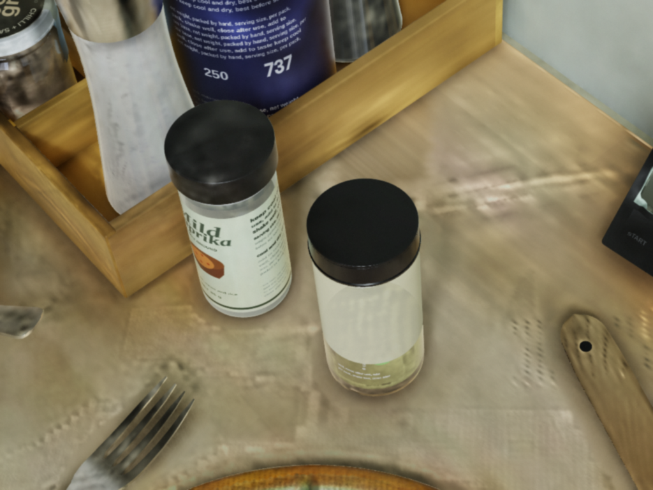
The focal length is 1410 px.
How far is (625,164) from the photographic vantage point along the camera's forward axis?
0.746 m

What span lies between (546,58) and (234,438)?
29.0cm

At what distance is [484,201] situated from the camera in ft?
2.423

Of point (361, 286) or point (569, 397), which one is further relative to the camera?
point (569, 397)

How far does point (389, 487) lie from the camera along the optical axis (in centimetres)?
62.3

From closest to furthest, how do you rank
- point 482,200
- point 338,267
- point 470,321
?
point 338,267 → point 470,321 → point 482,200

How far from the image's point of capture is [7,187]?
0.771 metres

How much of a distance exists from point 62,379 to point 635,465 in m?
0.276

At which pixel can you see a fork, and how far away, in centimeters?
[106,476], 65.5 centimeters

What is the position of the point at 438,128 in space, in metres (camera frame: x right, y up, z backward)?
(0.061, 0.064, -0.772)

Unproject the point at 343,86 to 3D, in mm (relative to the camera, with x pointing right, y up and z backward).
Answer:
(9, 82, -730)

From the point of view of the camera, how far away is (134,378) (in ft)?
2.263

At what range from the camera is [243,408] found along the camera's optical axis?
0.674 metres

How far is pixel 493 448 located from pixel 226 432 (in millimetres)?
125

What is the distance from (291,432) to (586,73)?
0.871 ft

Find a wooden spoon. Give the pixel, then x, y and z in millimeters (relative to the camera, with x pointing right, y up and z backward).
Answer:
(590, 339), at (125, -45, -671)

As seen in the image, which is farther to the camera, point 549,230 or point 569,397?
point 549,230

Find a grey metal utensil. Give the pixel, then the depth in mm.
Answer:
(29,316), 622 mm

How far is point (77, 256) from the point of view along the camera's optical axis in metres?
0.738

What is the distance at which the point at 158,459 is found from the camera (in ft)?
2.170
